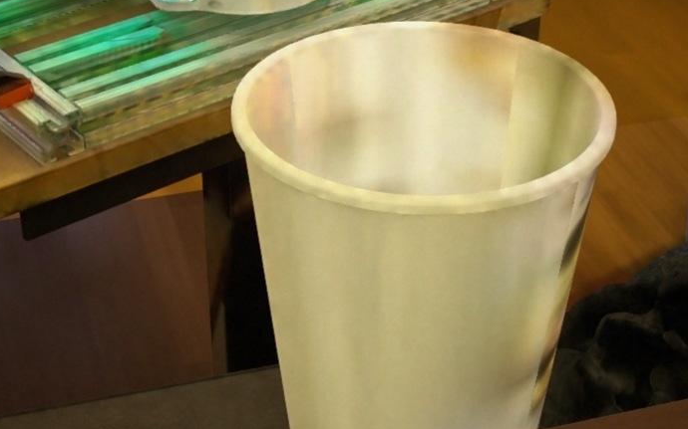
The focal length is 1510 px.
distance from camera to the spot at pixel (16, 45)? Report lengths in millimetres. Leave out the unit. 1328
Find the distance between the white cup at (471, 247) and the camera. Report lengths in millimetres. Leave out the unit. 316
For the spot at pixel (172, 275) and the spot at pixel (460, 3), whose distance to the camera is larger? spot at pixel (172, 275)
